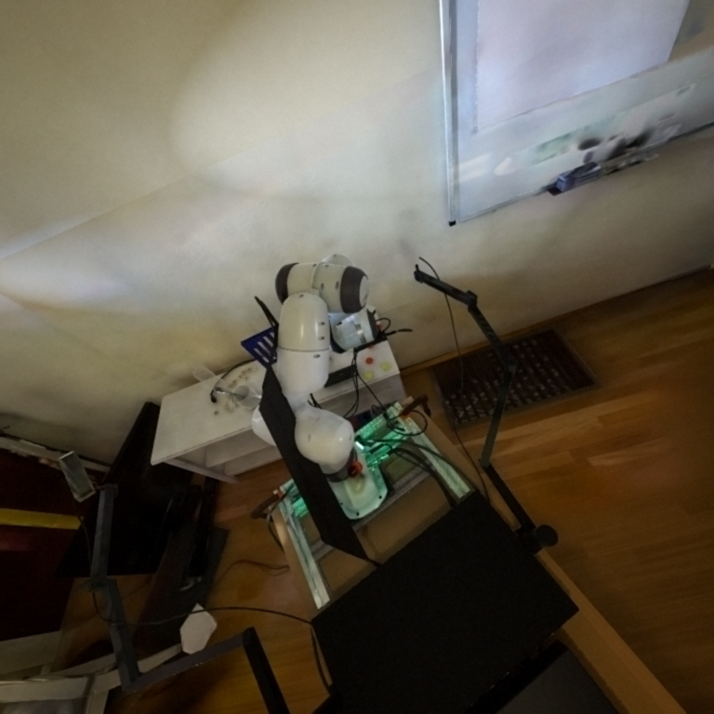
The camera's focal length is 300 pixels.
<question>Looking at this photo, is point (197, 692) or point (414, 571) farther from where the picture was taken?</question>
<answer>point (197, 692)</answer>
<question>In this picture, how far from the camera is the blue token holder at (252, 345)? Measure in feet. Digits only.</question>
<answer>4.2</answer>
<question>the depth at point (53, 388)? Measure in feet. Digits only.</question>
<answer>5.0</answer>
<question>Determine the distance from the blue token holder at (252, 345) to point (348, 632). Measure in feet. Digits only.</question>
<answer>3.3</answer>
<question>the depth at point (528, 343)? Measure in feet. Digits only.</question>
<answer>6.0</answer>
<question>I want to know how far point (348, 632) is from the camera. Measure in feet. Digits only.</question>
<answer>2.4</answer>
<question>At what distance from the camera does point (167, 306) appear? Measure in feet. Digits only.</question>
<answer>4.1</answer>
